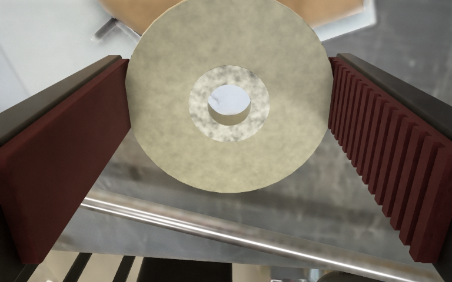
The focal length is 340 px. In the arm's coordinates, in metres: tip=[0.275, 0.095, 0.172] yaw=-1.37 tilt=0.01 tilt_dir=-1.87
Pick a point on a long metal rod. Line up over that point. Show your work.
Long metal rod: pixel (369, 268)
Going straight down, the gripper lands at: (228, 36)
Error right in the picture ≈ 0.094 m
Error up in the picture ≈ -0.145 m
Picture right, in the arm's axes = (cos(yaw), sin(yaw)) = (cos(-1.37), sin(-1.37)) = (0.199, -0.980)
Picture up, in the arm's axes = (-sin(yaw), cos(yaw)) = (0.980, 0.199)
Move = error right · picture right + error up · picture up = 0.094 · (0.199, -0.980) + (-0.145) · (0.980, 0.199) = (-0.123, -0.121) m
Target = tip + move = (0.275, 0.095) + (-0.123, -0.121) = (0.152, -0.026) m
Length of the move = √((-0.123)² + (-0.121)²) = 0.173 m
Lined up already (within 0.02 m)? 0.173 ≥ 0.02, so no
